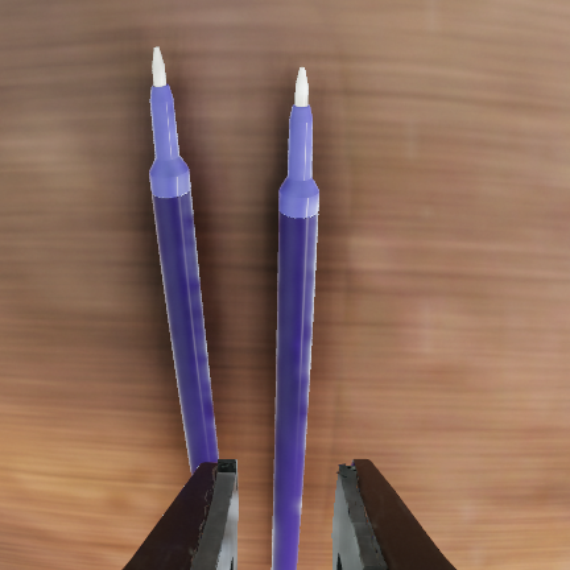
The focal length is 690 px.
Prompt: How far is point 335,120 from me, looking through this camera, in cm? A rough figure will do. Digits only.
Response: 9

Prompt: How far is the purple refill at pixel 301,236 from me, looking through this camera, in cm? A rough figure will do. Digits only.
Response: 9

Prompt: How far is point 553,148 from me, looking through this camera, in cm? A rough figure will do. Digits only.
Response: 9

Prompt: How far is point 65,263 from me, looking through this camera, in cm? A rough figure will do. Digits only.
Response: 10

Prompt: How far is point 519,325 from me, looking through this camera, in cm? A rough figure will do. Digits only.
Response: 11

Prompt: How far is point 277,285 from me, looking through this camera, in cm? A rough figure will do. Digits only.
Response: 10

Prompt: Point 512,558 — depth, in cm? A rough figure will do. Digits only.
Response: 14

